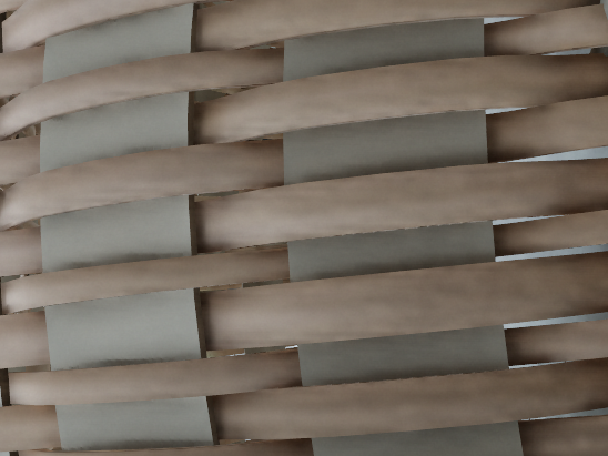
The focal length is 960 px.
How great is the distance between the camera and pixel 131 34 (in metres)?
0.072

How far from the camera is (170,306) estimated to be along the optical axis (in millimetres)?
69

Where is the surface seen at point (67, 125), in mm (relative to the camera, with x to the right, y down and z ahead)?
(-18, -8, 74)

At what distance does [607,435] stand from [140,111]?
0.131ft

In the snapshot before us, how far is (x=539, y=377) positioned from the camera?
0.061 m

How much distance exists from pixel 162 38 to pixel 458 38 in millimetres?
22

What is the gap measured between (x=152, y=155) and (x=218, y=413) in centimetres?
1.9

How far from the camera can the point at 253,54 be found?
0.068 metres

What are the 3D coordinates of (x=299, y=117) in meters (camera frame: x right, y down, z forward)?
(0.000, -0.007, 0.065)

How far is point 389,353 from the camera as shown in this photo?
0.209ft

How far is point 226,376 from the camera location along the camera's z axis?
0.066m

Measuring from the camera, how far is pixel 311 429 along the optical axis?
0.064 meters

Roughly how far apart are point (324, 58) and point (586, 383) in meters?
0.028

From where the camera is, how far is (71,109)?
0.238 feet

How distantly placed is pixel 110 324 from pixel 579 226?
0.034 metres

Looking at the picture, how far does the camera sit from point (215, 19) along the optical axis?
6.9cm

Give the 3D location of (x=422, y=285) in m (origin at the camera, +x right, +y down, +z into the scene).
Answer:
(0.008, 0.004, 0.062)
